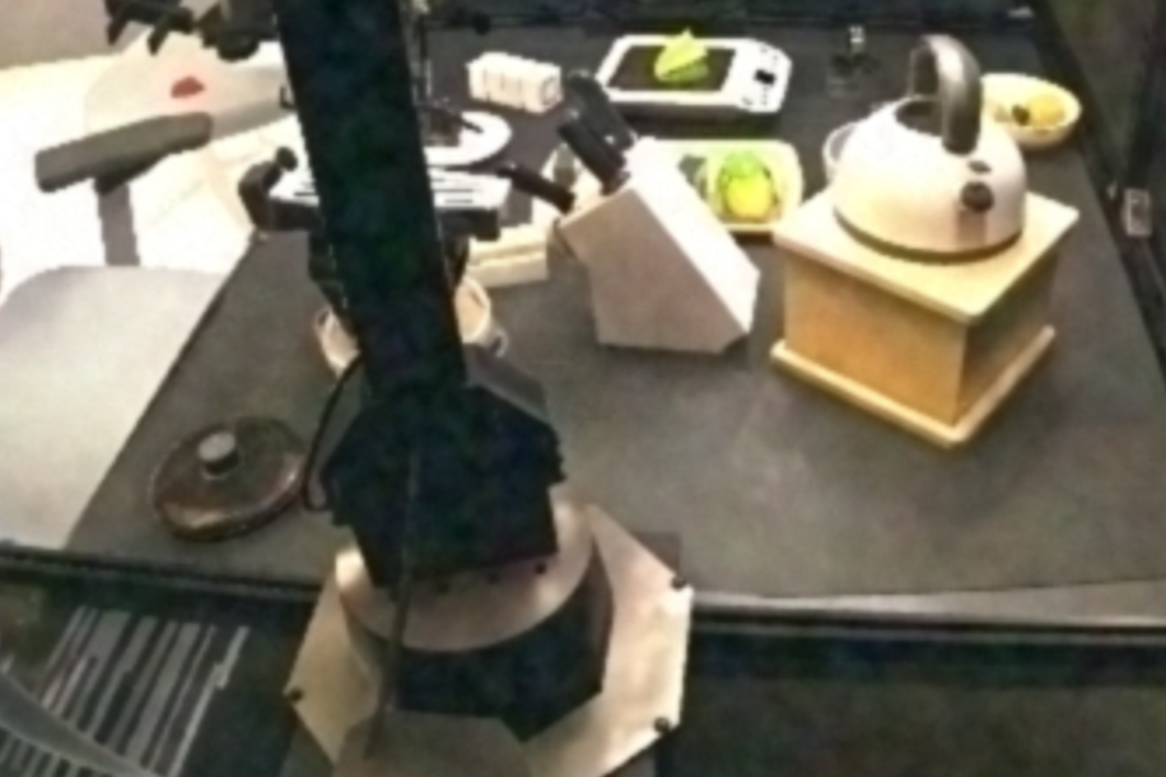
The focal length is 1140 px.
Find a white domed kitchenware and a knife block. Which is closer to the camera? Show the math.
White domed kitchenware: at (901, 197), depth ~ 65.6 cm
Knife block: at (653, 285), depth ~ 75.4 cm
Depths: 65.6 < 75.4
Closer to the camera: white domed kitchenware
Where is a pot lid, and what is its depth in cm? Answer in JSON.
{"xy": [215, 477], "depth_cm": 68.8}
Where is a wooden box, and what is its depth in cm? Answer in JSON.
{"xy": [922, 365], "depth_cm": 69.8}
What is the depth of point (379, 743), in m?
0.473
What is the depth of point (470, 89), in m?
1.138
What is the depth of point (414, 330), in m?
0.421
